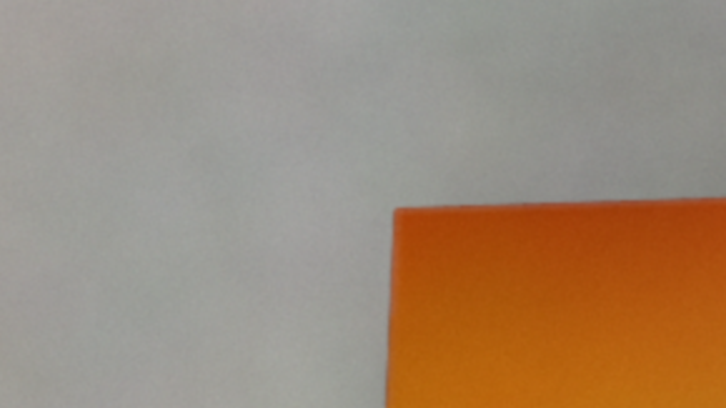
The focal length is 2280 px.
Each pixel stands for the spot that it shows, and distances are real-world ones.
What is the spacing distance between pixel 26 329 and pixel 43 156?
28 millimetres

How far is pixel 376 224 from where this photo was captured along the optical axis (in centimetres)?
34.5

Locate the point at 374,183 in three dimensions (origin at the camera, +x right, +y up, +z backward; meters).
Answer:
(0.002, 0.003, -0.347)

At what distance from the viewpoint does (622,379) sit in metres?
0.211

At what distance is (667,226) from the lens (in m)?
0.216

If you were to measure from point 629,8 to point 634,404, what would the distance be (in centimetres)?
14.9

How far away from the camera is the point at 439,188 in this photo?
13.57 inches

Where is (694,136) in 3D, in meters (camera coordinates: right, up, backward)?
(0.050, 0.010, -0.340)

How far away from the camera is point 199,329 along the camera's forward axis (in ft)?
1.129

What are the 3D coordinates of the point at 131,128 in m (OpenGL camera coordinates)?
(-0.036, 0.012, -0.359)

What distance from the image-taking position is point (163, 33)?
1.194 feet

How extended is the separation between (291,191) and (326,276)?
15mm

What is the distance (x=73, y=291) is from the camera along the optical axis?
0.351m

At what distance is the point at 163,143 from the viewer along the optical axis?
14.05 inches

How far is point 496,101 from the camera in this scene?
13.71 inches
